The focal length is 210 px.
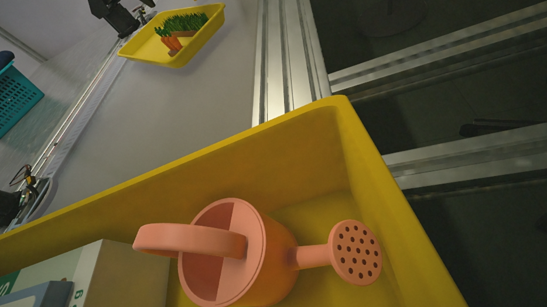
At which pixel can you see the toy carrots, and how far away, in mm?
[170,38], 365 mm

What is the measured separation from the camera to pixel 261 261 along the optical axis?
93 mm

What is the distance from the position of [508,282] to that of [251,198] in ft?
2.98

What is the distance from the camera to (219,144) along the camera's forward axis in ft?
0.32

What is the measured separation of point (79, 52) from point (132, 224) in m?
1.07

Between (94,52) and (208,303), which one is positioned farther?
(94,52)

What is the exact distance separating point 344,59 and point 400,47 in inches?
11.96

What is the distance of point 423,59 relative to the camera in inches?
7.46

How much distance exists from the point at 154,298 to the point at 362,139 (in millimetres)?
177

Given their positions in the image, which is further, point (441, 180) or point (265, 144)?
point (441, 180)

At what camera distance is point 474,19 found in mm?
1132

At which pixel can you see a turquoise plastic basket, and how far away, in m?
[10,71], 0.619 m

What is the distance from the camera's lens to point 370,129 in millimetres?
1032

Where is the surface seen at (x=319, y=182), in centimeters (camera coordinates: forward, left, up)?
(13.4, -2.9, -1.9)

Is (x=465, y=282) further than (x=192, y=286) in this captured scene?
Yes

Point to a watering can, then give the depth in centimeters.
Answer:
[229, 272], 9.6 centimeters

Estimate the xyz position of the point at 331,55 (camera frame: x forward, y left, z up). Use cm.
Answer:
(142.8, -39.0, 65.2)

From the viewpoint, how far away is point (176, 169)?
0.339ft

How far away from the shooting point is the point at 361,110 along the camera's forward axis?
111.1cm

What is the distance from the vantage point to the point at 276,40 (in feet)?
1.01
